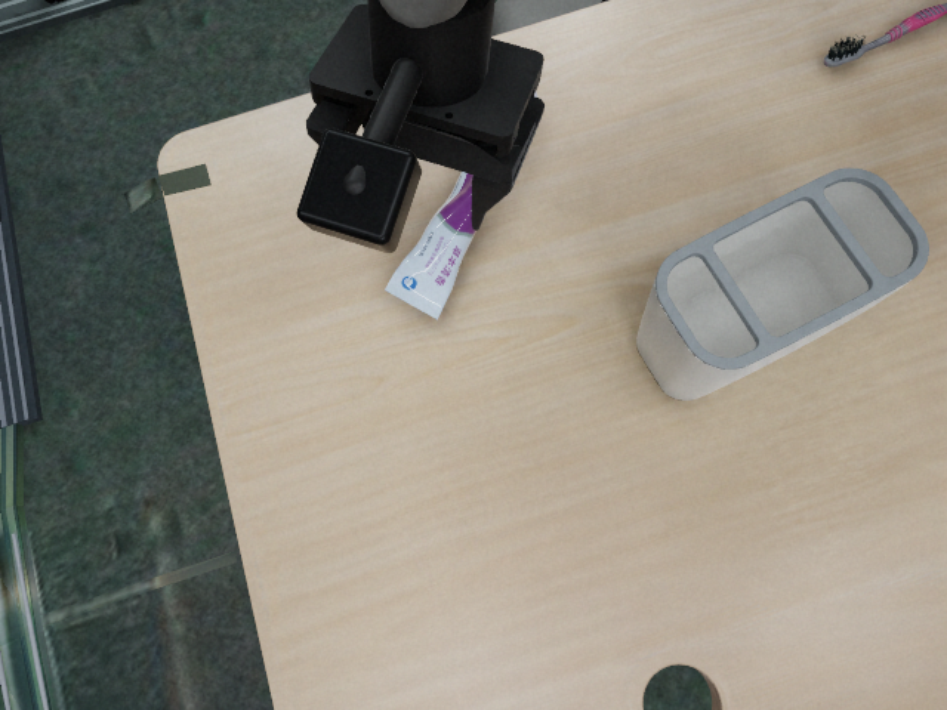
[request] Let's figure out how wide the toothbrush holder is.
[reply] Just about 3.2 inches.
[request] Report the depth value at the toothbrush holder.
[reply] Close to 21.3 inches.
